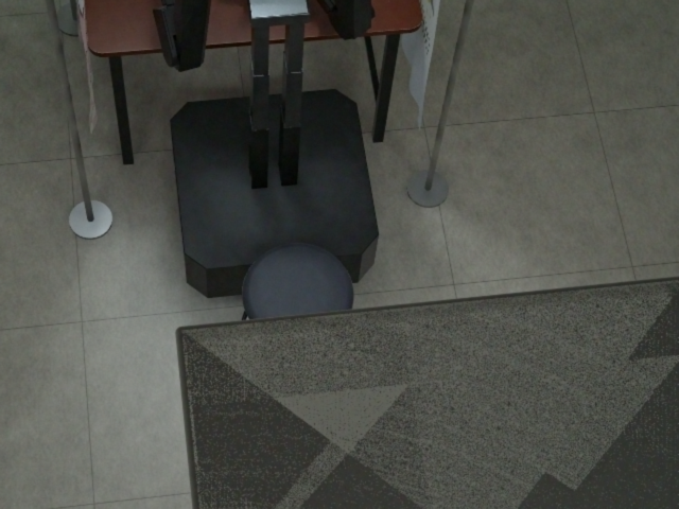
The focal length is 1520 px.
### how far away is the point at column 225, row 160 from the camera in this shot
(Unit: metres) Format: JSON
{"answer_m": 4.82}

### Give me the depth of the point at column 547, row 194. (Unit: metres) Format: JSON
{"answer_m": 5.12}

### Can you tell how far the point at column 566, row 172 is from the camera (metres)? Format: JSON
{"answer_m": 5.16}

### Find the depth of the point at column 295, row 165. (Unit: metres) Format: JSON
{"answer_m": 4.68}

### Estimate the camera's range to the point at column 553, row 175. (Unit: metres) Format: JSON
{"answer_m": 5.15}

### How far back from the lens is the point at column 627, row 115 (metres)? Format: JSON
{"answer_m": 5.28}

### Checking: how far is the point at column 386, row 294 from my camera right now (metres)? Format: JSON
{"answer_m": 4.92}

